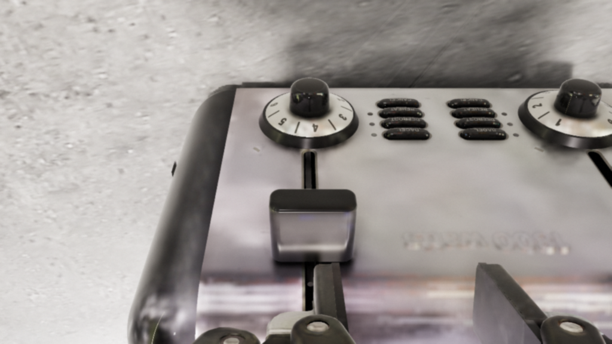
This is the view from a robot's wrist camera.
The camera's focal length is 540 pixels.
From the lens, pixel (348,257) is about 205 mm away.
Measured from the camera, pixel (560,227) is 223 mm away.
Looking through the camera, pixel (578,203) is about 235 mm away.
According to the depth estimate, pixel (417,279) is 202 mm from the camera.
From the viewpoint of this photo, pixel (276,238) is 198 mm away.
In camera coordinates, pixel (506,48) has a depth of 315 mm.
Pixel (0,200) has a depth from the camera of 384 mm.
